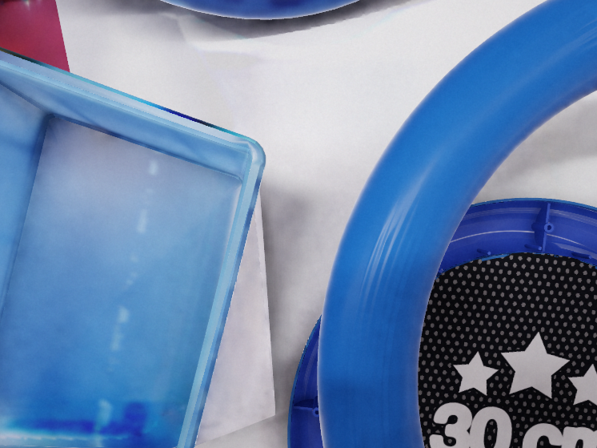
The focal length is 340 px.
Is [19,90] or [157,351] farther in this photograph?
[157,351]

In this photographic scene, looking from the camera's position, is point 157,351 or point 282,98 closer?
point 157,351

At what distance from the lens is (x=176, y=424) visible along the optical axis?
210 millimetres

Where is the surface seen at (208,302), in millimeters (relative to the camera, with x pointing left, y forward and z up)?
(52, 208, -46)

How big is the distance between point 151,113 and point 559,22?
14.6 cm

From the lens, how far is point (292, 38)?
0.231 metres

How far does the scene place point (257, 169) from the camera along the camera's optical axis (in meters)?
0.139

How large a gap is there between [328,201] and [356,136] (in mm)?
48

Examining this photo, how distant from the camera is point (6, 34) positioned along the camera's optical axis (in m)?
0.250

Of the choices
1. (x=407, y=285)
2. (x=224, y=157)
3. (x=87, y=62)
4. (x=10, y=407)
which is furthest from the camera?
(x=87, y=62)

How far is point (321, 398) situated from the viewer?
119 millimetres

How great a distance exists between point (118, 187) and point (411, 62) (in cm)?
19.9

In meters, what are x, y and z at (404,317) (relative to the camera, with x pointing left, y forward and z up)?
(-0.034, 0.107, -0.030)

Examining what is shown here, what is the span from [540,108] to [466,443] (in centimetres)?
21.1

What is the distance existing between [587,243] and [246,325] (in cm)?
23.3

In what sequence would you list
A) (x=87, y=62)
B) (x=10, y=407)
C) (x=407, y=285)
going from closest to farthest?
(x=407, y=285) < (x=10, y=407) < (x=87, y=62)

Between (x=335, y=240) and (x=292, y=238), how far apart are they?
0.030 meters

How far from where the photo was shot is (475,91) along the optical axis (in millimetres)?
102

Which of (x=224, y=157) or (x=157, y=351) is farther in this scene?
(x=157, y=351)

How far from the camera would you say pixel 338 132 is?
0.755 ft

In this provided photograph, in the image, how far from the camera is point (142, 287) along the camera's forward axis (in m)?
0.204

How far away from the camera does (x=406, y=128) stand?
0.112 metres

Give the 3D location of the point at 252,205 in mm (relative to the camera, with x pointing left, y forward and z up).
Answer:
(18, 141, 8)
